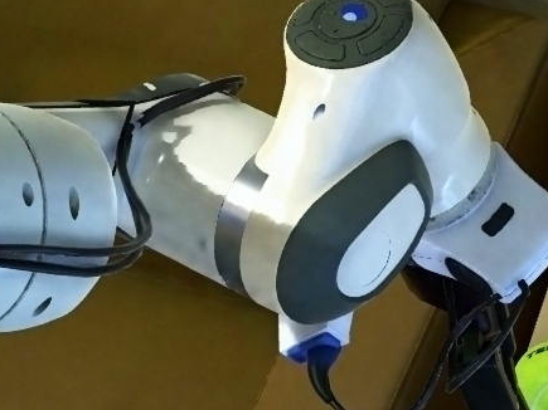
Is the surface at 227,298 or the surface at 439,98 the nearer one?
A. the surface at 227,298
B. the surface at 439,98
B
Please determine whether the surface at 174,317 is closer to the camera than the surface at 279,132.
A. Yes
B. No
B
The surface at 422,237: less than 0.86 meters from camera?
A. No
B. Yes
A
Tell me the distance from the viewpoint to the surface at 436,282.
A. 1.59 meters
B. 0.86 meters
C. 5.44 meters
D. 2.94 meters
A
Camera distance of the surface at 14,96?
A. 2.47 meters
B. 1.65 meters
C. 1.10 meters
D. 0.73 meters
A
